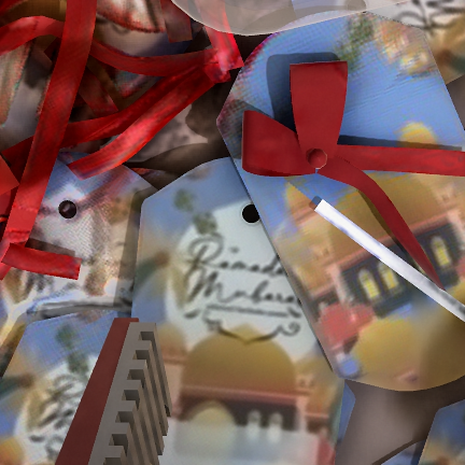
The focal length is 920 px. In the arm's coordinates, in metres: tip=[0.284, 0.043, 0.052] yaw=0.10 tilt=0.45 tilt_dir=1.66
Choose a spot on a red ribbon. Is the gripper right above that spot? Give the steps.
Red ribbon: at (58, 90)
Where the gripper would land: (373, 235)
Gap right in the image ≈ -0.077 m
Gap up in the image ≈ 0.038 m
Image right, in the arm's axes = (cos(yaw), sin(yaw)) = (cos(0.10), sin(0.10)) = (0.995, 0.100)
Image up, in the arm's axes = (-sin(yaw), cos(yaw)) = (-0.100, 0.995)
Move = gap right * image right + gap up * image up = -0.077 * (0.995, 0.100) + 0.038 * (-0.100, 0.995) = (-0.080, 0.030) m
New position = tip + move = (0.284, 0.043) + (-0.080, 0.030) = (0.204, 0.073) m
Length of the move = sqrt((-0.080)^2 + 0.030^2) = 0.085 m
Lined up (within 0.02 m)? 0.085 >= 0.02, so no
